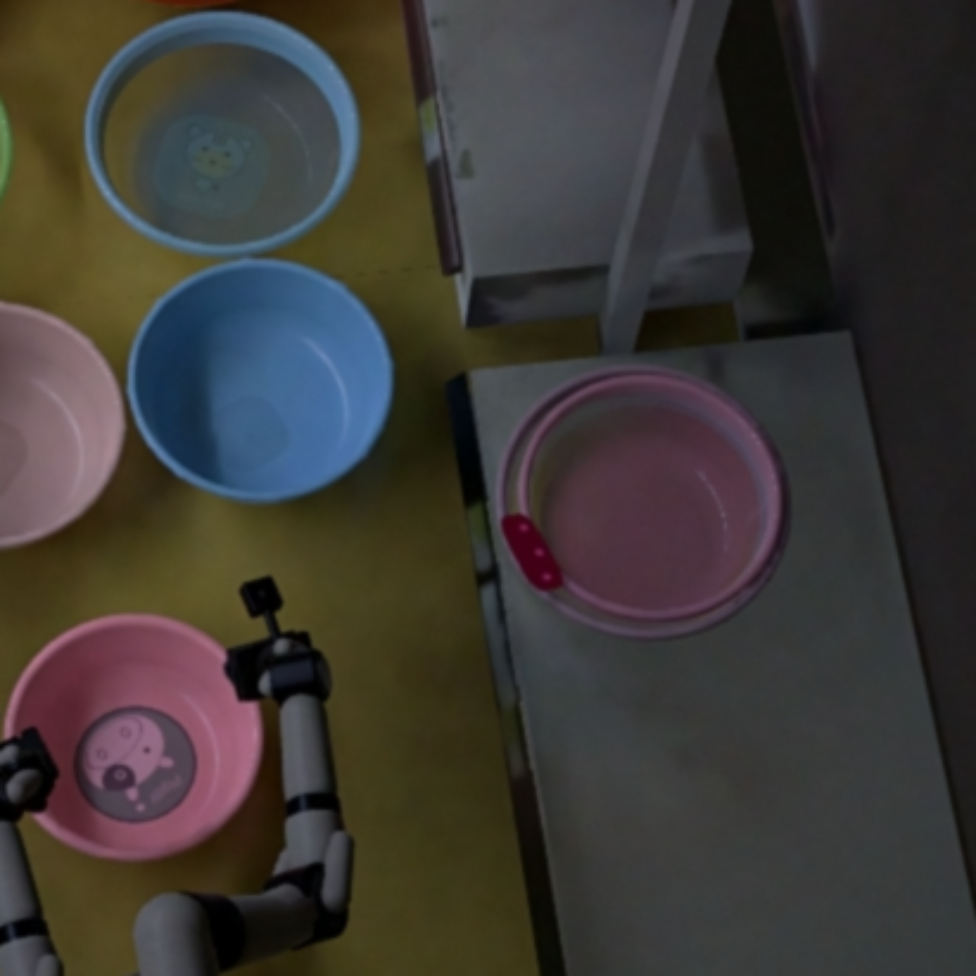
Quick check: width of the clear blue basin located at [252, 141]? Measure in m. A rough figure will do. Tell me briefly.
Best guess: 0.4 m.

Is the light blue basin located at [222, 383]'s width under 0.48 m? (Y/N)
Y

How distant is the light blue basin located at [222, 383] from the clear blue basin located at [252, 141]? Measure in m. A rough figure will do. Tell me briefly.
That's roughly 0.4 m.

